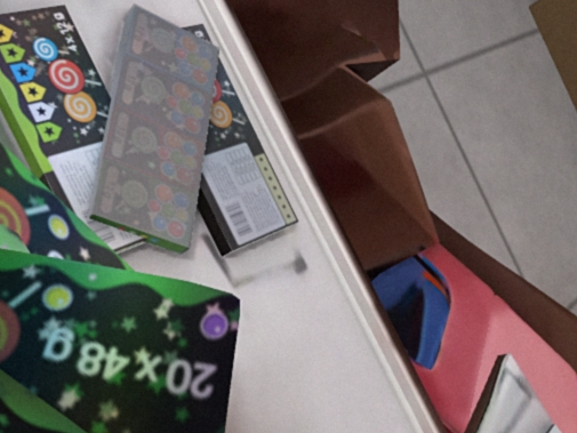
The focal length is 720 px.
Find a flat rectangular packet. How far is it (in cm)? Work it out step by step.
Pixel: (181, 87)
Opposite edges: (107, 120), (206, 138)
Span in the image = sqrt((206 - 107)^2 + (138 - 120)^2) = 101 px
Actual span ≈ 8.3 cm
Distance from the camera = focal length * actual span / span in the image = 720 * 8.3 / 101 = 59.2 cm
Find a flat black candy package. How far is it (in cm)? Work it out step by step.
Pixel: (30, 81)
Opposite edges: (20, 148), (110, 103)
Span in the image = sqrt((110 - 20)^2 + (148 - 103)^2) = 101 px
Actual span ≈ 8.0 cm
Distance from the camera = focal length * actual span / span in the image = 720 * 8.0 / 101 = 57.0 cm
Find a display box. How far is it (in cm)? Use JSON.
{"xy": [134, 333], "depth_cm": 35.9}
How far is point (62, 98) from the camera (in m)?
0.534
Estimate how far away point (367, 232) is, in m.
1.033
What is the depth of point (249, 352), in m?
0.603
